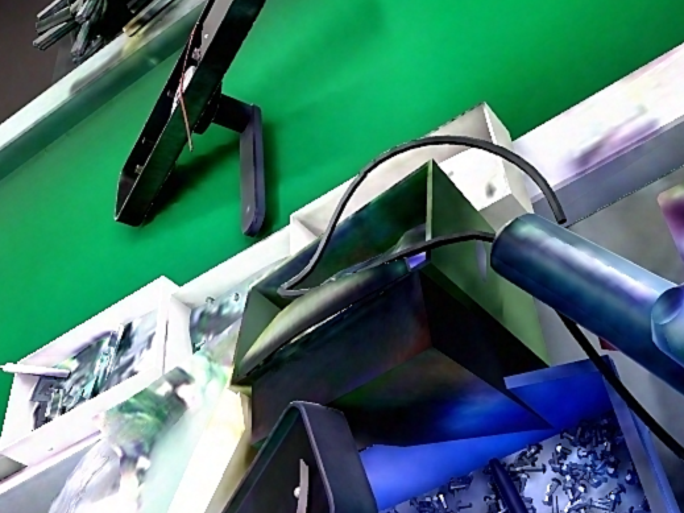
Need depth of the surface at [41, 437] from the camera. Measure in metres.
Depth: 0.598 m.

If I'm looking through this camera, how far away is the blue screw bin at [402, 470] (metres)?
The blue screw bin at [402, 470] sits about 0.397 m away.

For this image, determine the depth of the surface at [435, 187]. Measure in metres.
Maybe 0.395 m.

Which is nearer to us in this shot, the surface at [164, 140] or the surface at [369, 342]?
The surface at [369, 342] is closest.

